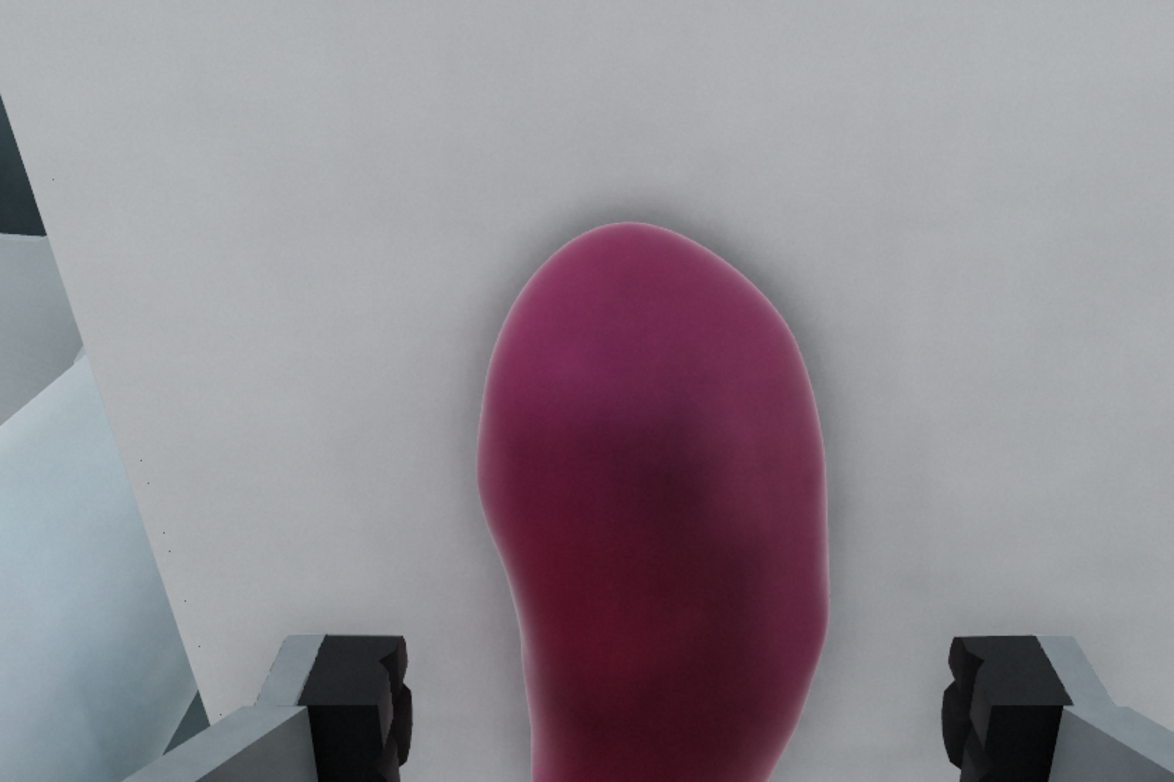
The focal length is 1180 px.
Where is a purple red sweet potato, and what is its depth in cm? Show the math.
Position in the image: (653, 725)
Edges: (492, 538), (827, 529)
Size in the image = √((827 - 492)² + (538 - 529)²) = 335 px
Physical size ≈ 4.3 cm
Distance = focal length × physical size / size in the image = 1180 × 4.3 / 335 = 15.1 cm
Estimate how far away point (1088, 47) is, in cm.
15.4
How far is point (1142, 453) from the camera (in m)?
0.179
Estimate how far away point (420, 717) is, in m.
0.201
